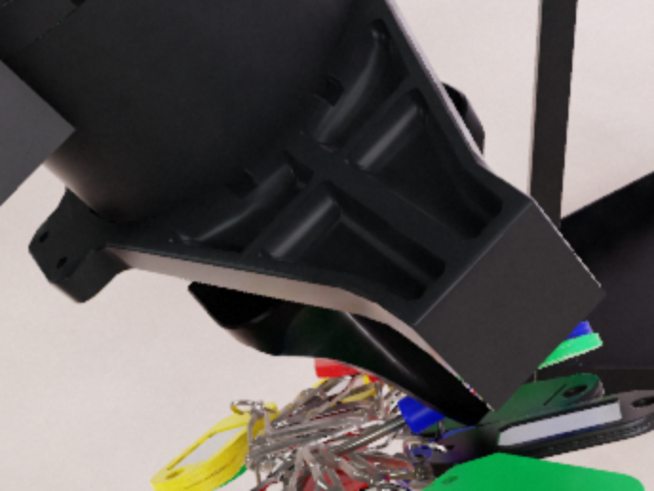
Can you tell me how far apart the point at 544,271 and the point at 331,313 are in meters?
0.065

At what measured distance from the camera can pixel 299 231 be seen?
16.0 cm

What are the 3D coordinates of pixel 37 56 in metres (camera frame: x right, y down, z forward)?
(-0.039, -0.026, 0.160)

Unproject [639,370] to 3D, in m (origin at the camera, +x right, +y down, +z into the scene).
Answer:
(0.106, 0.042, 0.398)

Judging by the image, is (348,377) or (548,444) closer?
(548,444)

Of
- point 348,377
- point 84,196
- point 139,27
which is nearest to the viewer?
point 139,27

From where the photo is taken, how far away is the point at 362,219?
0.507ft

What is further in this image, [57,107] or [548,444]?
[548,444]

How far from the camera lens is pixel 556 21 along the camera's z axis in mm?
353

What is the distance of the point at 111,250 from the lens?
0.187 meters

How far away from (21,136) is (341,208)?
0.046 metres

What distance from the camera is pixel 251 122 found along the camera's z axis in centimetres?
17.2

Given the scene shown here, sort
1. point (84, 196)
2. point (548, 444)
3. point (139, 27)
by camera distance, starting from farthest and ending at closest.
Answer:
1. point (548, 444)
2. point (84, 196)
3. point (139, 27)

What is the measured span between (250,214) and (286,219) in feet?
0.051

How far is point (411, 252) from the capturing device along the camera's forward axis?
0.144 metres

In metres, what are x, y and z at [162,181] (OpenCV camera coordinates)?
(-0.025, -0.009, 0.175)

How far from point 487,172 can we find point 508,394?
0.027 metres

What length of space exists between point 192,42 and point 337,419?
6.20 inches

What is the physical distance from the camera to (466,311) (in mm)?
132

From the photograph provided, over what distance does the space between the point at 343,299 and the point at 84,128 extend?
49 millimetres

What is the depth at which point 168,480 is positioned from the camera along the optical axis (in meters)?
0.292

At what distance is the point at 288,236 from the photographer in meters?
0.160
